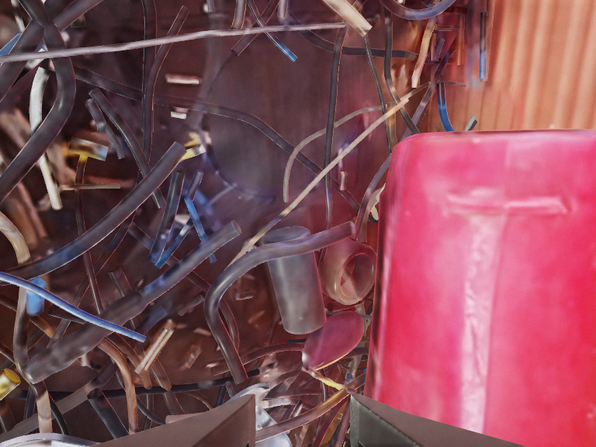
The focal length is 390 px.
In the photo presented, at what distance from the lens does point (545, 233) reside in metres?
0.121

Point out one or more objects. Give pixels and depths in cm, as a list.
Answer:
- grey cylinder (299,303): 18.7 cm

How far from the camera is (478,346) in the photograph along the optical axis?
132 mm

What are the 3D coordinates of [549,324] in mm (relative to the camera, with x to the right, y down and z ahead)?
(83, 34, 129)

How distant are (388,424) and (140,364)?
121mm

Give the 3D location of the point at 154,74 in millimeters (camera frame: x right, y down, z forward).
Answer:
(-50, -52, 135)

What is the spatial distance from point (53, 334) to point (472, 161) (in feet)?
0.505

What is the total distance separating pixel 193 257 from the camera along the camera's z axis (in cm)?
14.4

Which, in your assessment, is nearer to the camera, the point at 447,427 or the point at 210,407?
the point at 447,427

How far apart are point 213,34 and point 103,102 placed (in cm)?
3.9

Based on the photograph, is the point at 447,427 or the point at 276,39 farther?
the point at 276,39

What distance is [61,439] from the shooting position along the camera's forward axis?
119 mm

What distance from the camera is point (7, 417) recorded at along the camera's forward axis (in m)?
0.131

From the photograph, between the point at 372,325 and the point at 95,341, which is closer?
the point at 95,341

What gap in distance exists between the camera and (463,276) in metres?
0.130

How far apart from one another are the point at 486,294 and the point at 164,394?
0.139m

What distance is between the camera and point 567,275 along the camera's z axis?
0.410 ft

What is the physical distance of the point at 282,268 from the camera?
178 mm
